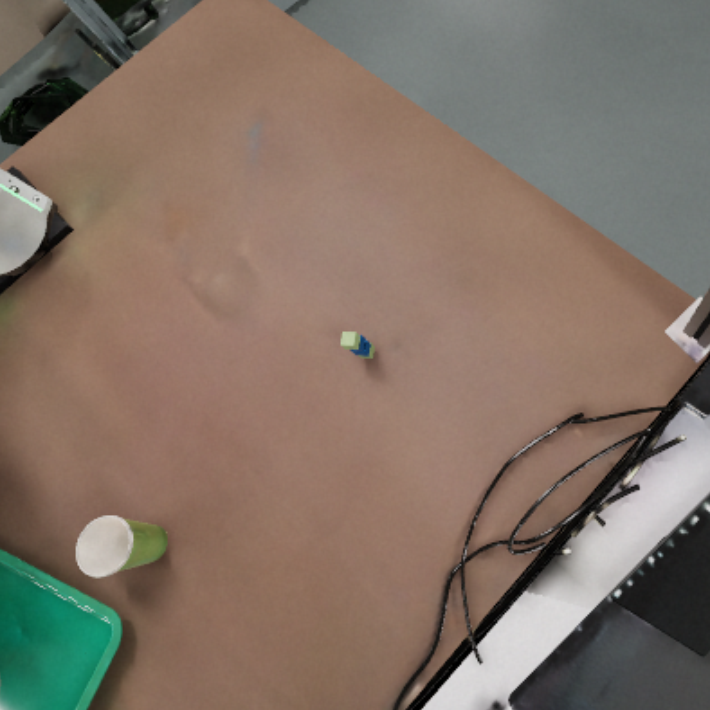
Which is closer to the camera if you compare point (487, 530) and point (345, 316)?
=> point (487, 530)
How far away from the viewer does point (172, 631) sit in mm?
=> 881
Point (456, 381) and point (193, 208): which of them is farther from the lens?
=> point (193, 208)
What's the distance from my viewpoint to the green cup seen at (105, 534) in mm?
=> 889
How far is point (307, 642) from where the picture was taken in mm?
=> 813
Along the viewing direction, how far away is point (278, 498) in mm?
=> 881
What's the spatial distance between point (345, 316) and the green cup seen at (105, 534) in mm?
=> 428
